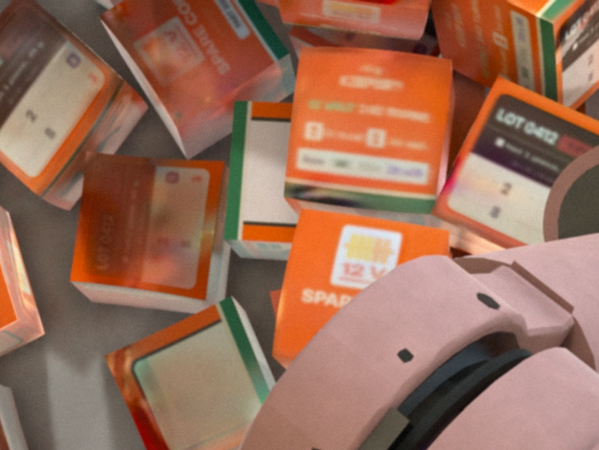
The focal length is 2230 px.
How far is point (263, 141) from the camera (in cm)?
76.1
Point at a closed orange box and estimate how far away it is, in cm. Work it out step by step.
Pixel: (194, 359)
Endpoints: (134, 424), (268, 364)
Apparent size = √((268 - 134)² + (424 - 364)²) = 147 px
Physical size ≈ 5.2 cm
Depth = focal length · physical size / apparent size = 2230 · 5.2 / 147 = 78.9 cm
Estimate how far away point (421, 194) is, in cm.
70.5
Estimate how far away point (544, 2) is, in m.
0.704
